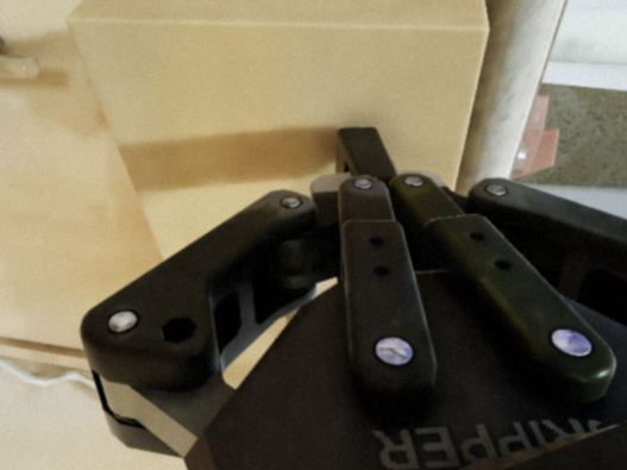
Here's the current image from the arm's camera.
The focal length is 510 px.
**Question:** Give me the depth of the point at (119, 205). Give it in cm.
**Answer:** approximately 33.8 cm

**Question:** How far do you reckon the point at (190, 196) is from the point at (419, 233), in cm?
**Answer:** approximately 12.0 cm

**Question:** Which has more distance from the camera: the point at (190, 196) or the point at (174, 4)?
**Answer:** the point at (190, 196)

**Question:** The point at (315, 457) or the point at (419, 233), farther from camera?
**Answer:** the point at (419, 233)

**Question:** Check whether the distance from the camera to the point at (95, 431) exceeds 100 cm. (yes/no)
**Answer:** no

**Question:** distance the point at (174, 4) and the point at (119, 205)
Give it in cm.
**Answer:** approximately 21.2 cm

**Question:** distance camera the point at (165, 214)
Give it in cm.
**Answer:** approximately 21.7 cm

